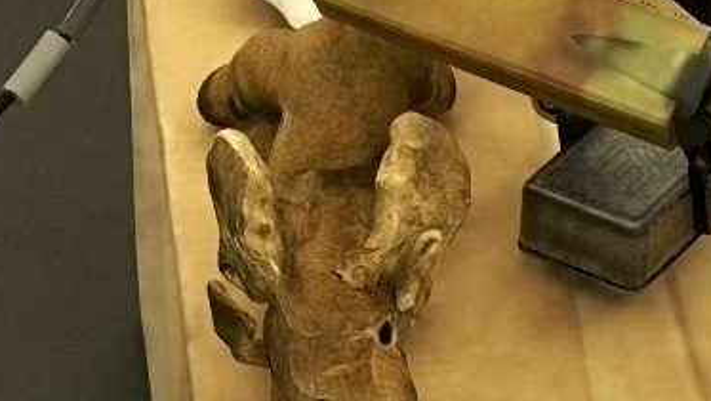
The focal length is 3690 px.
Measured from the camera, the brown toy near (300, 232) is 1.3 m away.
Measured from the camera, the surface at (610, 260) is 1.3 m away.
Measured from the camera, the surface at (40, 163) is 1.9 m away.
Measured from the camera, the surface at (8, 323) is 1.8 m away.
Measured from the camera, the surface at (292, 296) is 1.3 m away.
